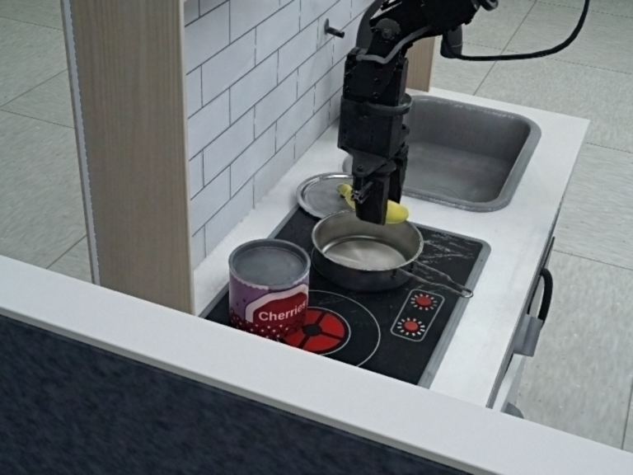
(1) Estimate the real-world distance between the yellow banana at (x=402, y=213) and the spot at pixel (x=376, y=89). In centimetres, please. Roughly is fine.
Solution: Around 12 cm.
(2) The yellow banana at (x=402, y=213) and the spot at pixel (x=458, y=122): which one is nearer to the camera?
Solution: The yellow banana at (x=402, y=213).
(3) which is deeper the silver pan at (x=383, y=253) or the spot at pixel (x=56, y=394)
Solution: The silver pan at (x=383, y=253).
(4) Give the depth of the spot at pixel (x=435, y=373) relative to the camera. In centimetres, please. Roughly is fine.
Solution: Around 68 cm.
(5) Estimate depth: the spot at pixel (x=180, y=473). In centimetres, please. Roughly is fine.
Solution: Around 32 cm.
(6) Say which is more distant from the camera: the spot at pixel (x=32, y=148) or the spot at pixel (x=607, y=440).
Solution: The spot at pixel (x=32, y=148).
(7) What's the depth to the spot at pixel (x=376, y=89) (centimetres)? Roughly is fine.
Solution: Around 69 cm.
